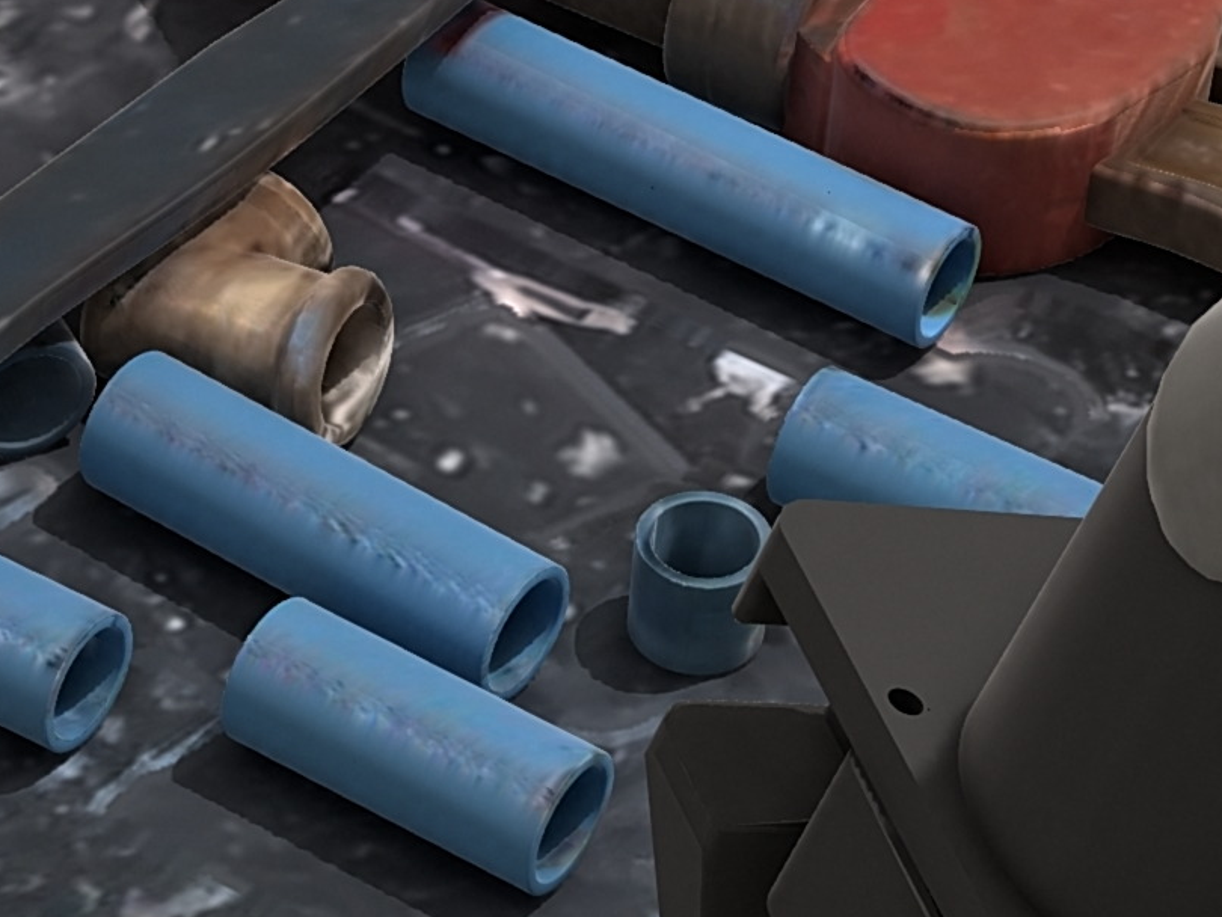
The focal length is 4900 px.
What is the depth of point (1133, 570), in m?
0.47
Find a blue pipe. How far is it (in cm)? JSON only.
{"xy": [501, 94], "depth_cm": 75.9}
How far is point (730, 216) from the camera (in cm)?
74.7
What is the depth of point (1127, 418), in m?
0.74
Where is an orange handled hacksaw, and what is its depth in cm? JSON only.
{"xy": [263, 118], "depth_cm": 72.2}
